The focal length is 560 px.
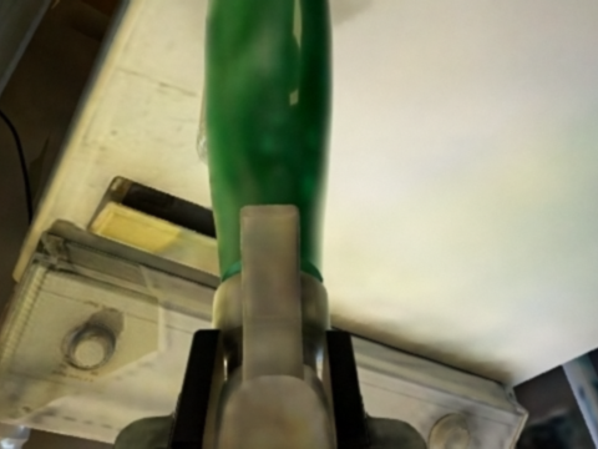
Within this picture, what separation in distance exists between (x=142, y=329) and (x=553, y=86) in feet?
1.512

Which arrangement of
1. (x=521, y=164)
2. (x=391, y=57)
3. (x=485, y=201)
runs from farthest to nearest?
(x=485, y=201) > (x=521, y=164) > (x=391, y=57)

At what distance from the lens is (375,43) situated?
432mm

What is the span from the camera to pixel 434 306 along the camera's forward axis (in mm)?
720

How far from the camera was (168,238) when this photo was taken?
1.869 ft

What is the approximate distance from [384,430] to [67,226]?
53.5 centimetres

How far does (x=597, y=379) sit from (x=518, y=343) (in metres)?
0.404

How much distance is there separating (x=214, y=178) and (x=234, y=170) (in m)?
0.012

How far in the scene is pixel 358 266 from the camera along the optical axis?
65.3 cm

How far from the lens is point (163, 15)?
0.406 meters

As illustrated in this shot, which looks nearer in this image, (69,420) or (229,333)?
(229,333)

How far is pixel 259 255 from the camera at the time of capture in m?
0.112

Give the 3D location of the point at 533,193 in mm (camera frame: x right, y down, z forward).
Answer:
(235, -31, 567)

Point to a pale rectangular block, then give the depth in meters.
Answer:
(194, 252), 0.592 meters

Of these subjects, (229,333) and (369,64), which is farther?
(369,64)

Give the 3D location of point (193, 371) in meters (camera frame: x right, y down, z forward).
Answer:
(-0.024, 0.033, 0.127)

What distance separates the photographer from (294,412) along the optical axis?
0.096 meters

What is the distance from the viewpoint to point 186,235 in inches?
22.12
